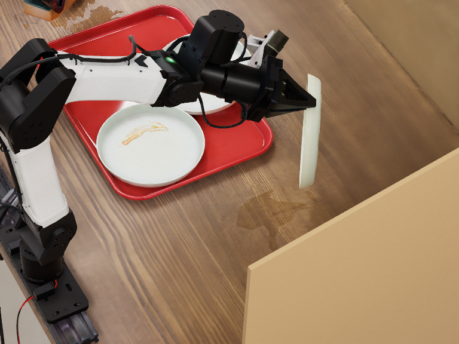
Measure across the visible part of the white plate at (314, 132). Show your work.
Real size ≈ 17.4 cm
Opposite edges: (307, 186), (314, 76)
Size in the image = √((314 - 307)² + (186 - 76)²) = 110 px
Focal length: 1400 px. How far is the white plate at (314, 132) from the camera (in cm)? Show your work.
Depth = focal length × real size / size in the image = 1400 × 17.4 / 110 = 221.5 cm
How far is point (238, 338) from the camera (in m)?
2.154
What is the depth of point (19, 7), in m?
2.615
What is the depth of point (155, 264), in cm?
224.1
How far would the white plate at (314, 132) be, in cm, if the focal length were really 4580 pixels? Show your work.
Depth = focal length × real size / size in the image = 4580 × 17.4 / 110 = 724.5 cm
